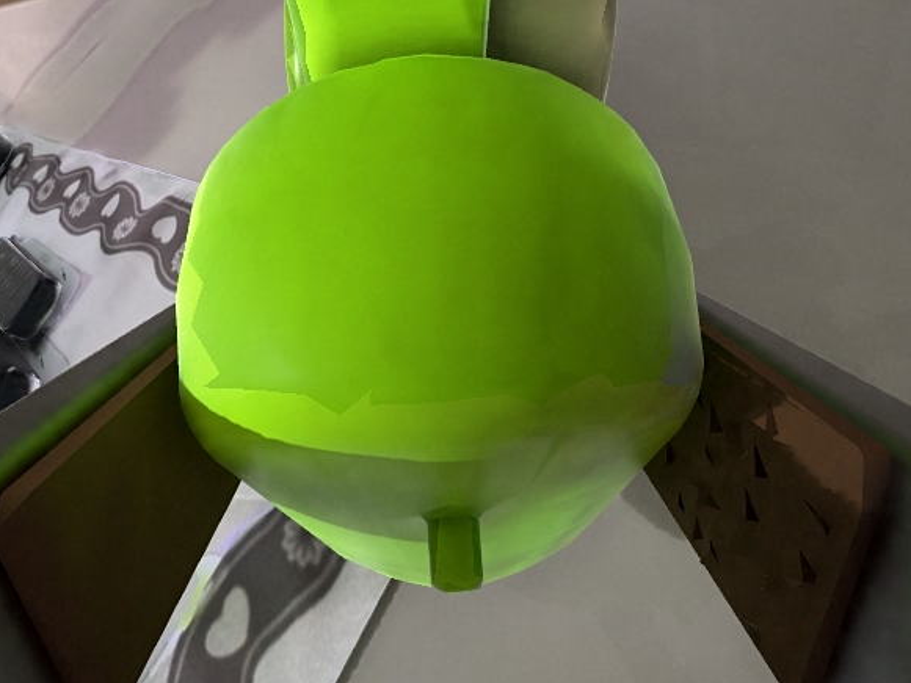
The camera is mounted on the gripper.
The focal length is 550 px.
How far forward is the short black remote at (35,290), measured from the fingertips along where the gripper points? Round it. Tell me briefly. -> Still 27 centimetres.
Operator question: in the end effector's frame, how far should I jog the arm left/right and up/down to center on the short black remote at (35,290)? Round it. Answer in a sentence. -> Move 26 centimetres to the left and 6 centimetres down.
